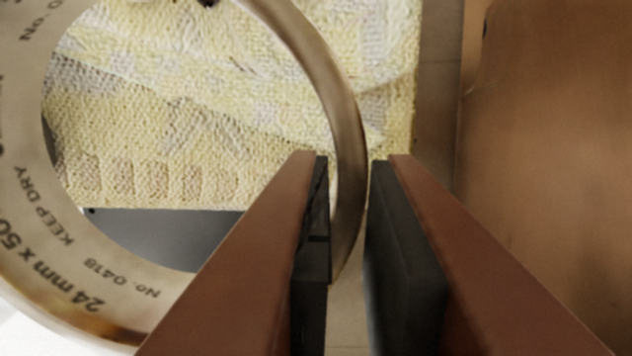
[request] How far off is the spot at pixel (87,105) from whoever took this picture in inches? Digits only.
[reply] 7.0
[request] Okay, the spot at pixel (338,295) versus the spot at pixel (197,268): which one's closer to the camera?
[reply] spot at pixel (197,268)
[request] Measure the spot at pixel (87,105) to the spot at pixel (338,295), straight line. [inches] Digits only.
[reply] 44.4
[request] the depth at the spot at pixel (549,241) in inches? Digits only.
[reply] 20.7
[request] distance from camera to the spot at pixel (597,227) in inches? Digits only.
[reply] 16.6
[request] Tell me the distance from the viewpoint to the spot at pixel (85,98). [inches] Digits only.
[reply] 7.0
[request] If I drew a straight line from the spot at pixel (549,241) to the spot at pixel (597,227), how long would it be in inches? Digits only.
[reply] 4.4
